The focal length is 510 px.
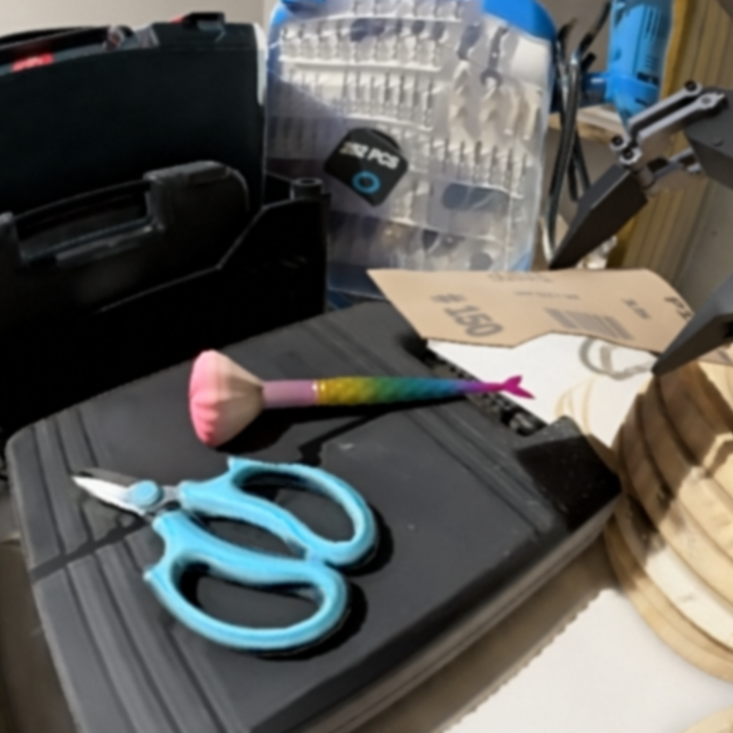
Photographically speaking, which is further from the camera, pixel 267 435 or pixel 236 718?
pixel 267 435

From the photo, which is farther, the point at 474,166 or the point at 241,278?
the point at 474,166

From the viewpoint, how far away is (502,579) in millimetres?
190

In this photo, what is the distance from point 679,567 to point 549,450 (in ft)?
0.309

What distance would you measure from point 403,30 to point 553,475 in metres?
0.355

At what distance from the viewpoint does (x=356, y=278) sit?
48.1cm

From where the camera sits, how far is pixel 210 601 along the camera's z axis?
0.174 meters

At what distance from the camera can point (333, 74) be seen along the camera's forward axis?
385mm

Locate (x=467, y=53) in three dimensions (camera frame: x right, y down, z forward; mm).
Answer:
(75, -256, 352)

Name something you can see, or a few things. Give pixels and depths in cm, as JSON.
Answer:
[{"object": "light blue scissors", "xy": [319, 586], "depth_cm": 17.2}, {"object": "stacked wooden board", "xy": [695, 550], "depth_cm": 18.7}]

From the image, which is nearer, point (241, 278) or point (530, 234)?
point (241, 278)

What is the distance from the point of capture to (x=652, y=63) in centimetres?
30.9

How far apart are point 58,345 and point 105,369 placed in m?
0.038

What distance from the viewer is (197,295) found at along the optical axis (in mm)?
319

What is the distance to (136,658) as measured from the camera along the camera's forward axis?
15.1cm

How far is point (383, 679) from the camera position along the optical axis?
0.155m

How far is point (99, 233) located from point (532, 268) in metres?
0.686

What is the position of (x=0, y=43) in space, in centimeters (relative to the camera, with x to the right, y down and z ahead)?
(-33.6, -32.1, 32.3)
